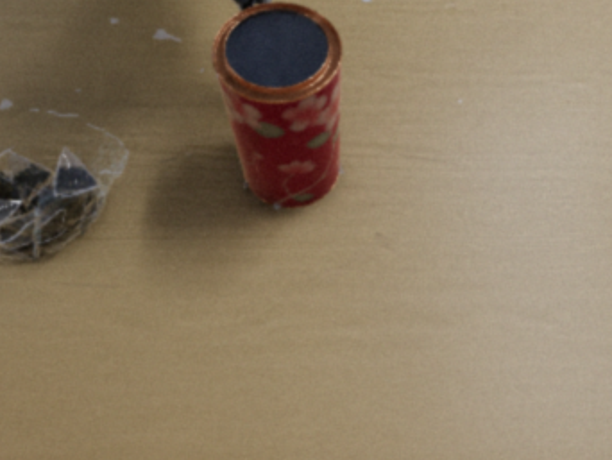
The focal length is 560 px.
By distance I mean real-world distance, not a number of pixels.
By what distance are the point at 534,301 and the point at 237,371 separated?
0.286 metres

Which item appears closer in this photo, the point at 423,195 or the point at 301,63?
the point at 301,63

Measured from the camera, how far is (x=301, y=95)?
16.72 inches

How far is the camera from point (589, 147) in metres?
0.593

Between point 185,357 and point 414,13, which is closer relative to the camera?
point 185,357

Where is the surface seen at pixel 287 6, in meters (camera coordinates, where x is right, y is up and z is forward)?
(-0.014, 0.185, 0.468)

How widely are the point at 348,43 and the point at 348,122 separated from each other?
0.379 ft

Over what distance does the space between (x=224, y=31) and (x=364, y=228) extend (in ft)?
0.742

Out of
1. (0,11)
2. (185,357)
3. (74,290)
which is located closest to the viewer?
(185,357)

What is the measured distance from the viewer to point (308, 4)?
2.300 feet

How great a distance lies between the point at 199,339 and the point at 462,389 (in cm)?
24.2

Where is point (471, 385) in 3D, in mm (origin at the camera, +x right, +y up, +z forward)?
(149, -140, 490)

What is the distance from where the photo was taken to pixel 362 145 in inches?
23.88

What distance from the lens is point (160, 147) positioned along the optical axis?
24.25 inches

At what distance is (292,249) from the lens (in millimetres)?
557

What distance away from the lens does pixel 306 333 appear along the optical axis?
0.519 metres

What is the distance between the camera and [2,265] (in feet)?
1.850
